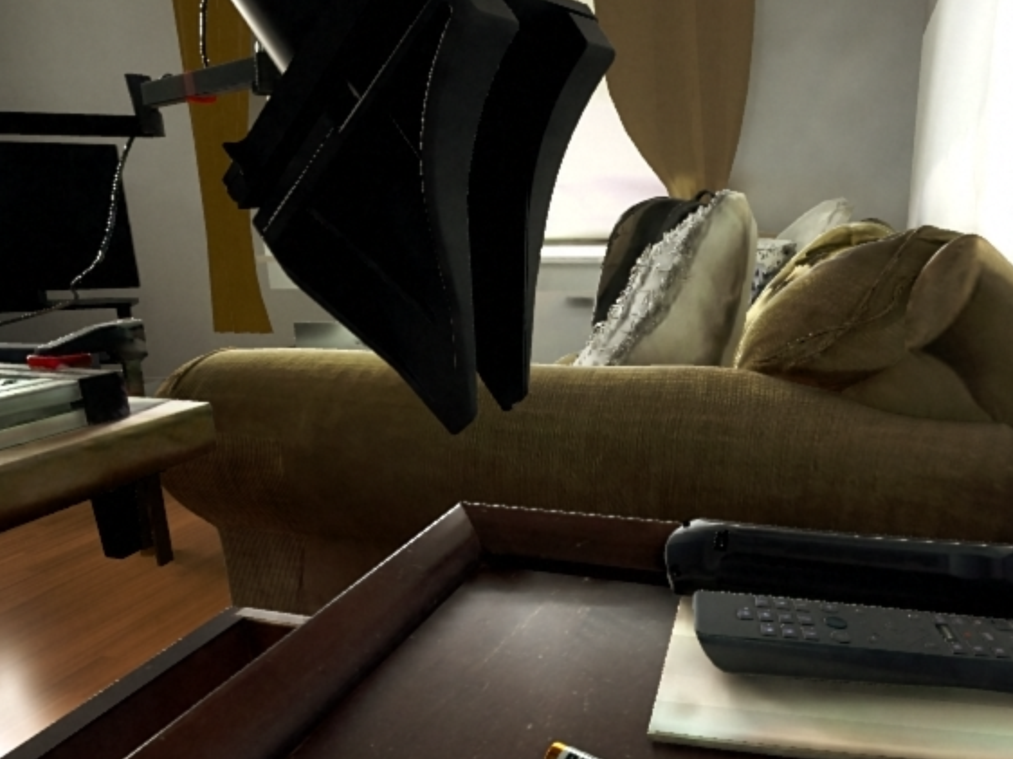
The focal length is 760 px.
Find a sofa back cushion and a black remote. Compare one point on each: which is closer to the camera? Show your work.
Sofa back cushion: at (862, 298), depth ≈ 70.4 cm
Black remote: at (784, 626), depth ≈ 34.6 cm
Compare the depths: 34.6 < 70.4
Closer: black remote
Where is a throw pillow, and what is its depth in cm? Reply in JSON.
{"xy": [658, 321], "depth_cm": 92.3}
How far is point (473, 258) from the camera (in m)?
0.258
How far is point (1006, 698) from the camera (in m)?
0.335
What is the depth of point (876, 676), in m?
0.337
